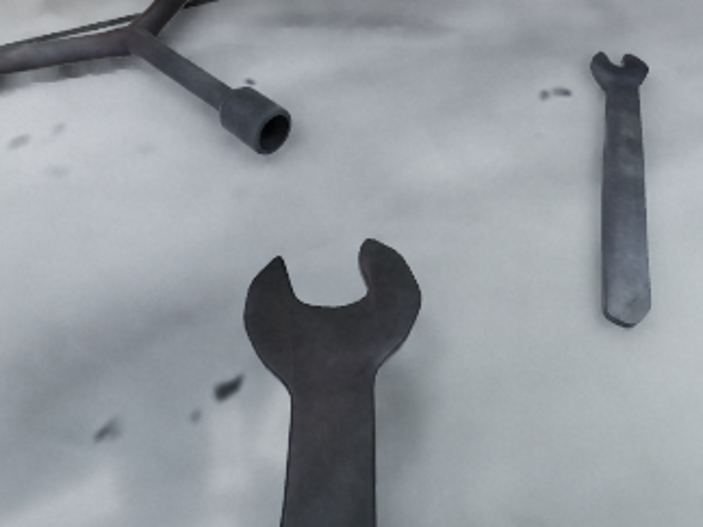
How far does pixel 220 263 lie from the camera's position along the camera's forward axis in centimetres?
15.6

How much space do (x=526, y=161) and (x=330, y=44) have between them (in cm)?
10.2

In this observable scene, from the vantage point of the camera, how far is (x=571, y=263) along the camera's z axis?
0.517ft

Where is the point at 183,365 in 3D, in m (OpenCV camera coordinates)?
(-0.047, 0.026, 0.139)

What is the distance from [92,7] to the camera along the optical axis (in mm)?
227

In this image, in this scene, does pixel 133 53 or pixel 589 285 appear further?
pixel 133 53

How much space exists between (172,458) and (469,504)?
0.073 meters

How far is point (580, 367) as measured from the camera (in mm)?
141

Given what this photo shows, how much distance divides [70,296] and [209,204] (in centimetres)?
5.1

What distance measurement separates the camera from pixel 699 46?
214 mm

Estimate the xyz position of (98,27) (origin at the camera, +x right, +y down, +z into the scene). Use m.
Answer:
(-0.121, -0.115, 0.219)

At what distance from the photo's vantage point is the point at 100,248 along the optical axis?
0.158 meters

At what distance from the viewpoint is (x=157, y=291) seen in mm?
150

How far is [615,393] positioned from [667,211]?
0.070 meters

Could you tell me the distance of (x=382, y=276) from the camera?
10.2 cm
